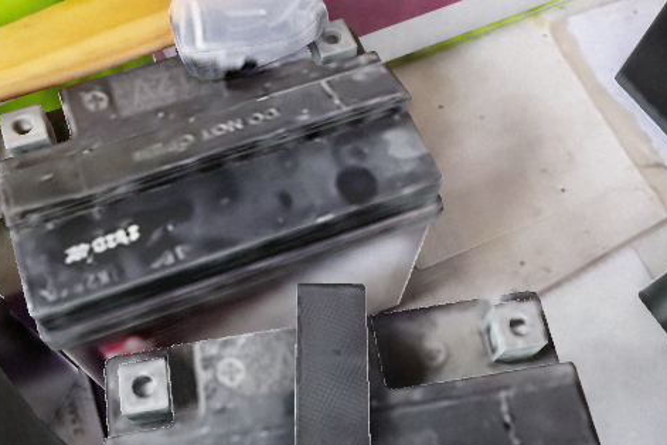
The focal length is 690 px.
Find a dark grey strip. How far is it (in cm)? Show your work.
Location: (325, 381)
Edge pixels: (294, 423), (369, 423)
Apparent span = 369 - 294 = 75 px
True span ≈ 1.6 cm
Depth = focal length × true span / apparent span = 690 × 1.6 / 75 = 14.7 cm
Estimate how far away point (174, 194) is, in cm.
17.8
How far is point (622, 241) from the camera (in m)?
0.27
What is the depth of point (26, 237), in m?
0.17
